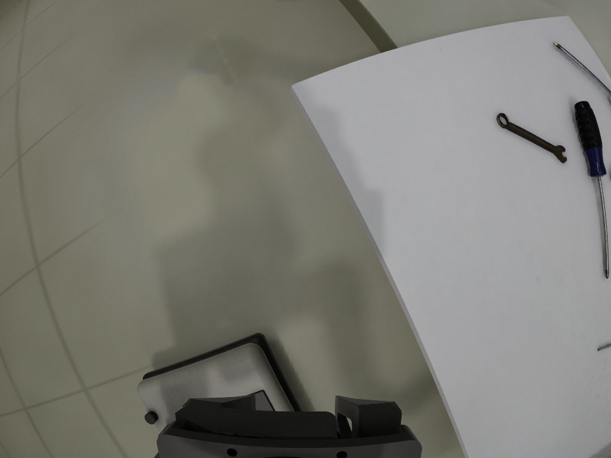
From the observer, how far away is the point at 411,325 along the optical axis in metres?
0.299

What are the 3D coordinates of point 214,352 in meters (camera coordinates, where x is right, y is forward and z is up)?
(-0.293, 0.902, -0.398)

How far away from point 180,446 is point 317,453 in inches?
2.04

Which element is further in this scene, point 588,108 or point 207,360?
point 207,360

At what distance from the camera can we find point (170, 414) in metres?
0.787

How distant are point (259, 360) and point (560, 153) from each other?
85.1 centimetres

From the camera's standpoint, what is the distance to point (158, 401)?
2.593ft

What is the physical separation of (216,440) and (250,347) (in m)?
0.800

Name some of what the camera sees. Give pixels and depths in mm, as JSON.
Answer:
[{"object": "dark brown combination wrench", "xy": [532, 137], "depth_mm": 303}]

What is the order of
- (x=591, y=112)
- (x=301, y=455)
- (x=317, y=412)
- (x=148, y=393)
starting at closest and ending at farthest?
1. (x=301, y=455)
2. (x=317, y=412)
3. (x=591, y=112)
4. (x=148, y=393)

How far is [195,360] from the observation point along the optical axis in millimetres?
895

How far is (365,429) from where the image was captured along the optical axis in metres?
0.118

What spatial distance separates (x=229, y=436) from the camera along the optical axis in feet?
0.311

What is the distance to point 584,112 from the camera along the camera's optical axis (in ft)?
0.928

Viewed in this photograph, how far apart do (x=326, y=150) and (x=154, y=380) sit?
909mm

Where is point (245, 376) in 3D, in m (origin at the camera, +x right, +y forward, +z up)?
(-0.174, 0.804, -0.426)

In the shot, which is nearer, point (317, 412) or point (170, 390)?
point (317, 412)

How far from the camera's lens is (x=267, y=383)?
2.652 feet
